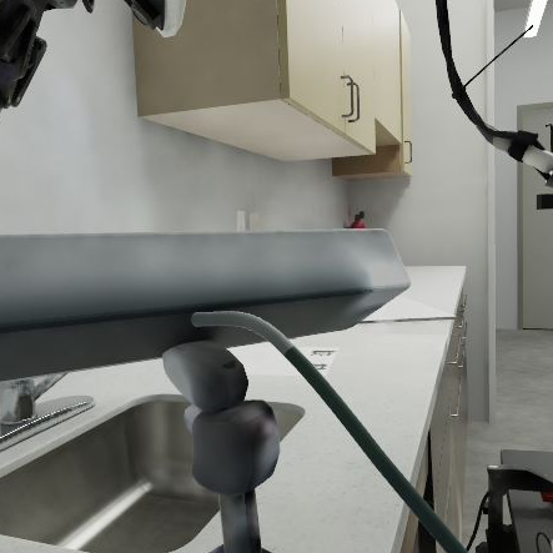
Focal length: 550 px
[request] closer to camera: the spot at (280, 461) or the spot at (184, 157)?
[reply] Of the spot at (280, 461) and the spot at (184, 157), the one in front from the camera's view is the spot at (280, 461).
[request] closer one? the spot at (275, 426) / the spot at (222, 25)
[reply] Of the spot at (275, 426) and the spot at (222, 25), the one in front from the camera's view is the spot at (275, 426).
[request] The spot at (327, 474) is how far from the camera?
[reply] Relative to the camera, the spot at (327, 474) sits at a depth of 0.542 m.
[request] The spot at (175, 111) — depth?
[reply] The spot at (175, 111) lies at roughly 1.174 m from the camera.
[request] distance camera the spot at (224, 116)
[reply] From the lens, the spot at (224, 116) is about 1.242 m away.
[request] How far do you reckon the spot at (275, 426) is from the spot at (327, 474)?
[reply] The estimated distance from the spot at (327, 474) to the spot at (275, 426) is 0.382 m.
